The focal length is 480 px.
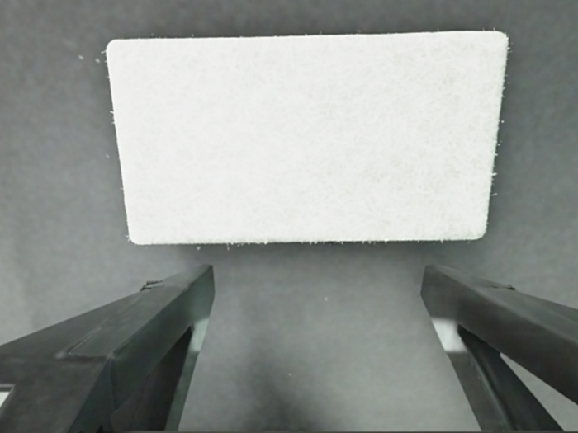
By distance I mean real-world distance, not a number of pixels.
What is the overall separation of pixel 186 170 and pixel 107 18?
0.058 meters

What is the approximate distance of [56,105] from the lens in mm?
157

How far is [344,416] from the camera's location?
0.199 meters

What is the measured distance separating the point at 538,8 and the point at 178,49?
112 millimetres

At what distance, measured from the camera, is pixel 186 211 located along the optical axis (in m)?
0.138

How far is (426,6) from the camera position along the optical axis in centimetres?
15.0

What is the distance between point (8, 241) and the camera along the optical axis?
0.565ft

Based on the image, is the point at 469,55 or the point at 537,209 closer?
the point at 469,55

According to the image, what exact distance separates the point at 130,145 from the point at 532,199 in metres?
0.137

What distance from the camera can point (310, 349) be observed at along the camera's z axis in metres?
0.189

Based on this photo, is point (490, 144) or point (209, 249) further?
point (209, 249)

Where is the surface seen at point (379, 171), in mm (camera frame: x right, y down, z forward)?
(25, -13, 135)

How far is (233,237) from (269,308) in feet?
0.172

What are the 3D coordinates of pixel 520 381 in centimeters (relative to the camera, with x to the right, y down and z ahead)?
(5.9, 4.2, 12.5)

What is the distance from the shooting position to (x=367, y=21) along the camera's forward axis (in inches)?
5.96

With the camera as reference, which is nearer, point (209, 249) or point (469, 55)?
point (469, 55)

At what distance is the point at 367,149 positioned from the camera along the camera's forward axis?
0.133 metres
